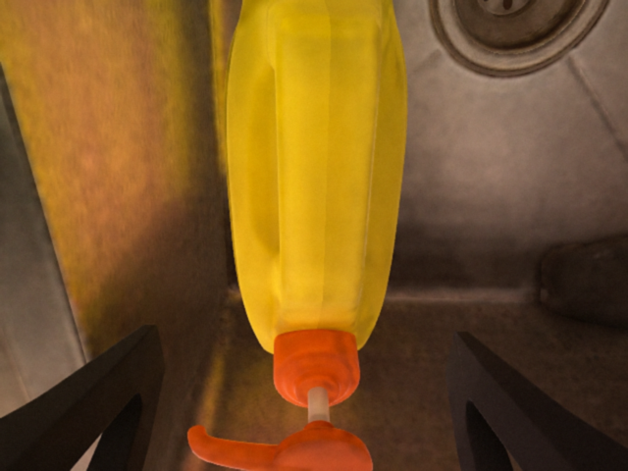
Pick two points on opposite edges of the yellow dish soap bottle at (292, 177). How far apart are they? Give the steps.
Physical size ≈ 6.2 cm
Opposite edges: (226, 177), (402, 177)
Size in the image = 402 − 226 = 176 px
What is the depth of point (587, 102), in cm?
32.9
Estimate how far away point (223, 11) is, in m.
0.295
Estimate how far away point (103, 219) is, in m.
0.165
